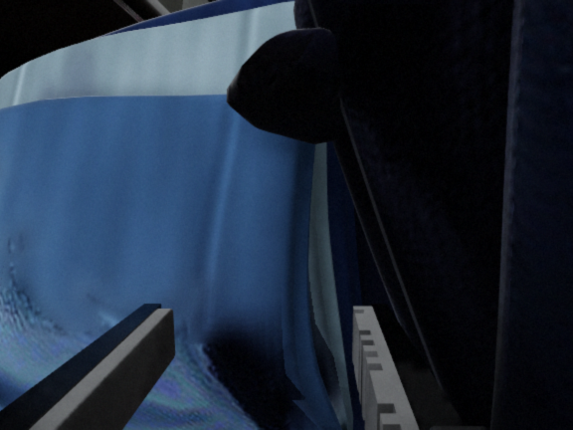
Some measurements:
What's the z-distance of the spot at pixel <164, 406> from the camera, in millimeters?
139 mm
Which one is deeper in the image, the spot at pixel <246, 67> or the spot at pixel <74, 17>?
the spot at pixel <74, 17>
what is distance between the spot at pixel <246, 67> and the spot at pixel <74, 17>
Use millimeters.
1157 mm
